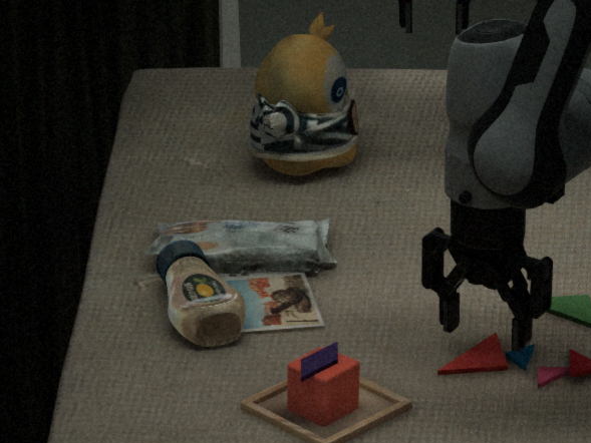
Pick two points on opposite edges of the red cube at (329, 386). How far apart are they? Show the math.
Physical span ≈ 7.1 cm
Opposite edges: (287, 386), (359, 386)
Span in the image = 359 − 287 = 72 px
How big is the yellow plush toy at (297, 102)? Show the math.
Physical span ≈ 15.5 cm
Opposite edges: (288, 36), (308, 174)
Span in the image = √((308 − 288)² + (174 − 36)²) = 139 px
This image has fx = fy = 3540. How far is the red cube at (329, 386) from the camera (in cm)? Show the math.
Distance = focal length × physical span ÷ span in the image = 3540 × 7.1 ÷ 72 = 349.1 cm
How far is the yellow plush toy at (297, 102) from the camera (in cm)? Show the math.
Distance = focal length × physical span ÷ span in the image = 3540 × 15.5 ÷ 139 = 394.7 cm
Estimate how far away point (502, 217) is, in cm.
348.9
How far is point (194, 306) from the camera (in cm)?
361.8
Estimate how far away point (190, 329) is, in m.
3.613
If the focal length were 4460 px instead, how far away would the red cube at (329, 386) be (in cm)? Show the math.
Distance = focal length × physical span ÷ span in the image = 4460 × 7.1 ÷ 72 = 439.8 cm
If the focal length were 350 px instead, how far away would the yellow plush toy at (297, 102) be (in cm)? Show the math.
Distance = focal length × physical span ÷ span in the image = 350 × 15.5 ÷ 139 = 39.0 cm
